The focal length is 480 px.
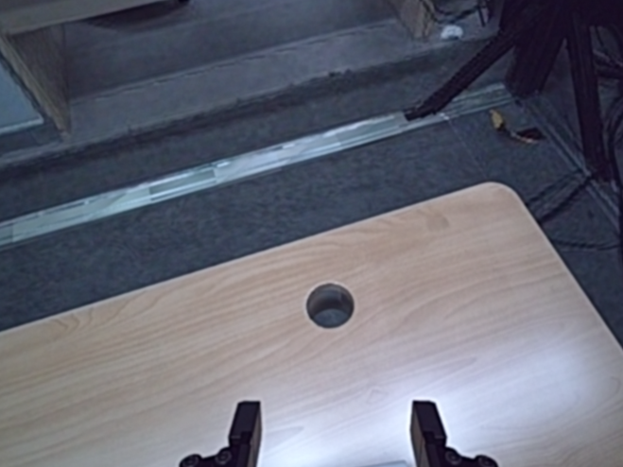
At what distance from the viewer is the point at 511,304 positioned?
0.473 metres

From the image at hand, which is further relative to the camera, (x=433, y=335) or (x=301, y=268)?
(x=301, y=268)

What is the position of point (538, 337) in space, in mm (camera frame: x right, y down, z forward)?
(219, 100, 455)

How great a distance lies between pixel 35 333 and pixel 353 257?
333 millimetres

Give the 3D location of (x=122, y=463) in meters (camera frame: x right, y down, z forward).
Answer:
(-0.165, 0.201, 0.422)

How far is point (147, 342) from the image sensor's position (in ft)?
1.570

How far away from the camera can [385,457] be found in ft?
1.344

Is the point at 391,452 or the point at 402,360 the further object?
the point at 402,360

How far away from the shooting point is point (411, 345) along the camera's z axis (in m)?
0.459

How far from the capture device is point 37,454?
431 mm

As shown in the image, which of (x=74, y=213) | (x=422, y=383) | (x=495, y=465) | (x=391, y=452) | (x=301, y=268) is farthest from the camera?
(x=74, y=213)

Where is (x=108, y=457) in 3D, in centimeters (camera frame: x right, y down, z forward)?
(-17.9, 19.7, 42.5)

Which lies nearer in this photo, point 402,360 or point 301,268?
point 402,360

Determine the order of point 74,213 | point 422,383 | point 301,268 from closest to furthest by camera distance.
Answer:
1. point 422,383
2. point 301,268
3. point 74,213

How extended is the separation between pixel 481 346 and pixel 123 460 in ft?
1.121

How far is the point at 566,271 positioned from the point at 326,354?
26.2cm

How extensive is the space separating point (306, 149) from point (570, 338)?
1.000 m

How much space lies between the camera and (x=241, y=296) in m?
0.498

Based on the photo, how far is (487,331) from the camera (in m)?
0.461

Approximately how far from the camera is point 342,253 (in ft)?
1.694

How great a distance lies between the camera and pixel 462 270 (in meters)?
0.496

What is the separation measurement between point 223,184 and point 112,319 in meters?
0.859

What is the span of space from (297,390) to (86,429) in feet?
0.635
